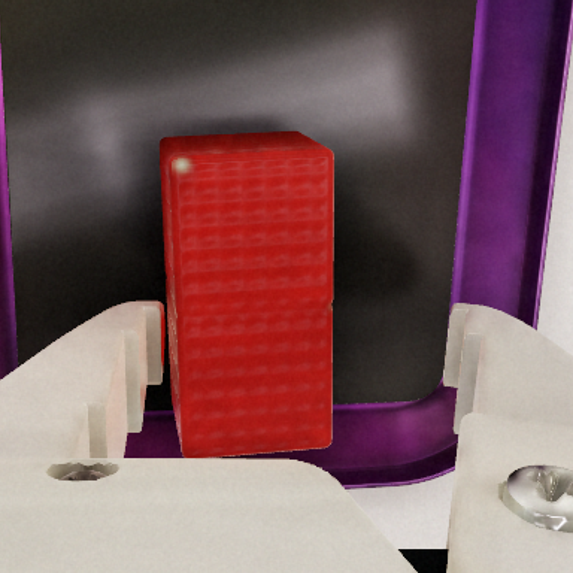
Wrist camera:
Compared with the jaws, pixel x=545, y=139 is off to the right.
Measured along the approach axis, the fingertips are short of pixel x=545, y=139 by 1 centimetre.
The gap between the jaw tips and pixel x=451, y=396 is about 4 centimetres.
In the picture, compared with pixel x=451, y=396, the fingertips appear higher.
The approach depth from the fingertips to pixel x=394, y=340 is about 1 centimetre.
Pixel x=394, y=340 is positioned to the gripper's right.
